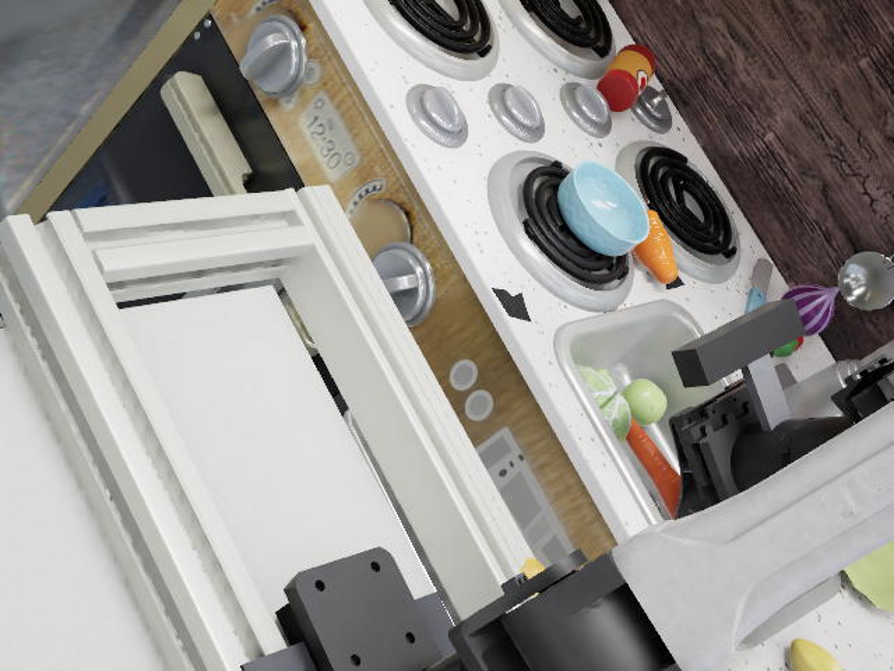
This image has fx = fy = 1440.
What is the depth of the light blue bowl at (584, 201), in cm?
104.3
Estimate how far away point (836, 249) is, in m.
1.224
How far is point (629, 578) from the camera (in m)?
0.618
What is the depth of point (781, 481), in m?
0.600
